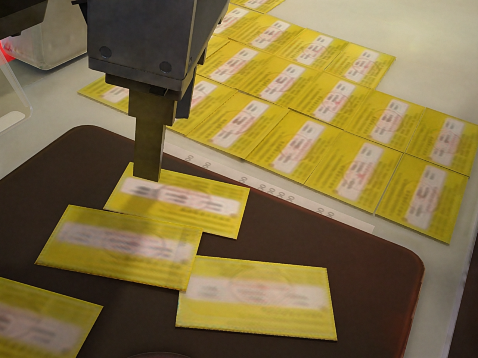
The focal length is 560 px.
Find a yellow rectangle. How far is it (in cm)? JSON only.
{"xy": [223, 216], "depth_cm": 37.8}
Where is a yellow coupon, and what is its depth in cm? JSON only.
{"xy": [235, 62], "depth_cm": 55.9}
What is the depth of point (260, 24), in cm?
64.0
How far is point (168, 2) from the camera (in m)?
0.222
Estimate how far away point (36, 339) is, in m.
0.288
